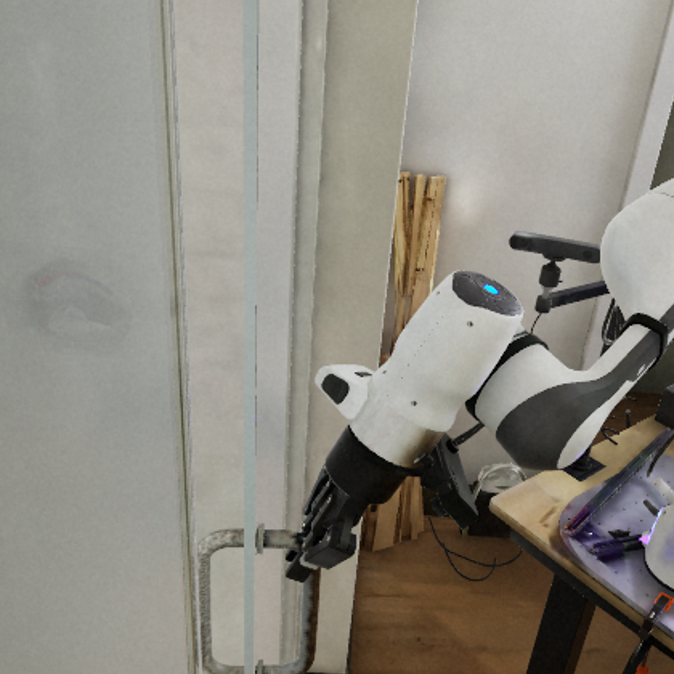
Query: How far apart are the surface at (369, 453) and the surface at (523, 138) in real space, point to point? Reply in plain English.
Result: The vector from the surface at (369, 453) to the surface at (523, 138) has a length of 5.1 feet.
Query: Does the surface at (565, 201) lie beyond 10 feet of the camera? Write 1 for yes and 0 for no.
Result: 0
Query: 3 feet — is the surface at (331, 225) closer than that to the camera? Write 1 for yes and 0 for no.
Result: 0
